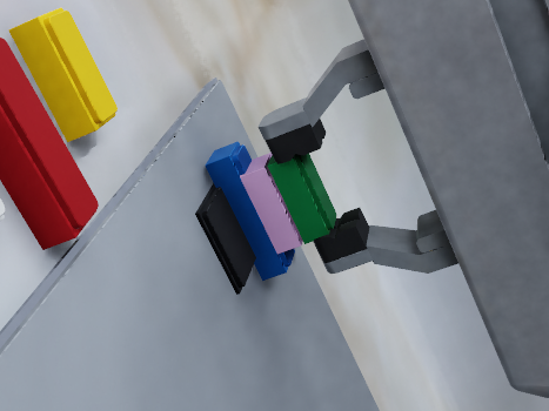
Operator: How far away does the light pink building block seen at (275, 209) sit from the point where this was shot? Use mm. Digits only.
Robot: 332
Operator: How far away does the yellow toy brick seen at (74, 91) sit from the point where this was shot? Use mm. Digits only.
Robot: 249
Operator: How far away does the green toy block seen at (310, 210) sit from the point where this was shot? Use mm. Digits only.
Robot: 330
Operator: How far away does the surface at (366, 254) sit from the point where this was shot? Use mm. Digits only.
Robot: 330
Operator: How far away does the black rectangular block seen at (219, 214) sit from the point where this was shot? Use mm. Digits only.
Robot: 321
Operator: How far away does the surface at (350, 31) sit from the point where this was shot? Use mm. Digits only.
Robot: 542
